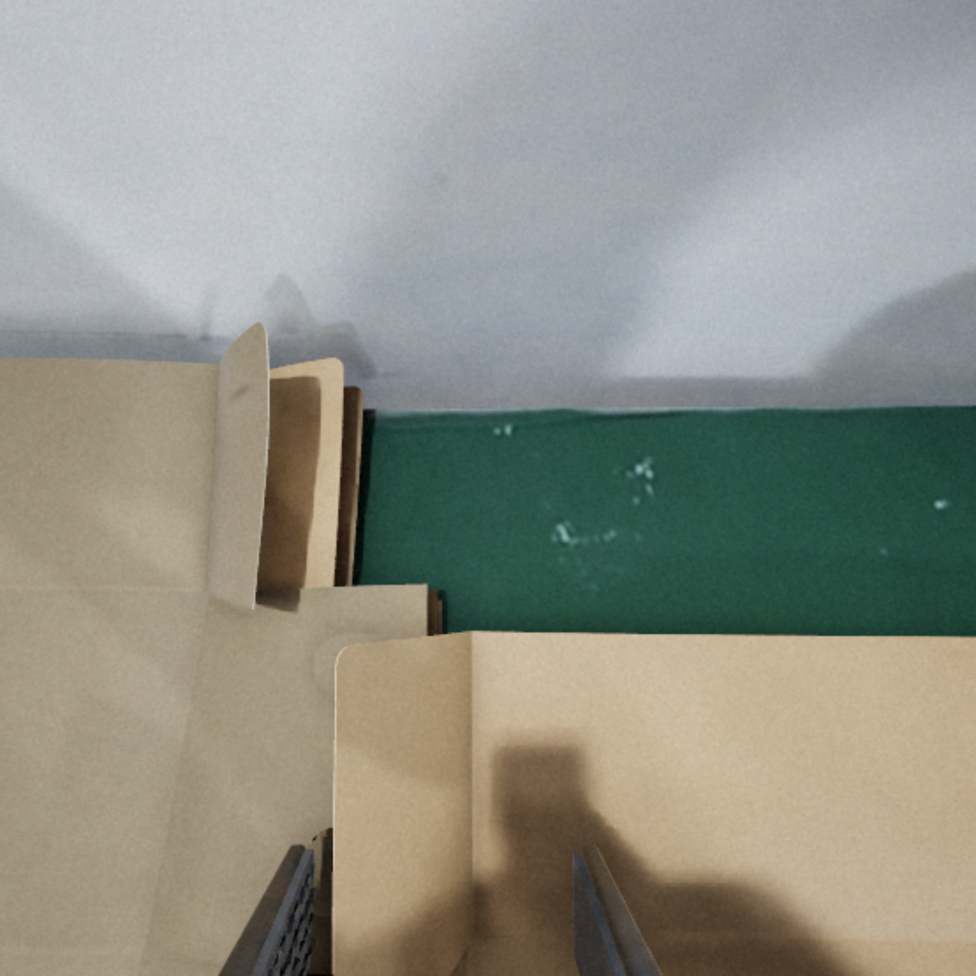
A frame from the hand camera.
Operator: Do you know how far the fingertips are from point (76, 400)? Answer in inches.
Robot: 8.3
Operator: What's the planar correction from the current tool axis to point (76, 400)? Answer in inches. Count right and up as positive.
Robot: [-5.7, 5.4]
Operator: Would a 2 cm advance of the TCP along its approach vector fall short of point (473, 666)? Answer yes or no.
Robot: Yes.
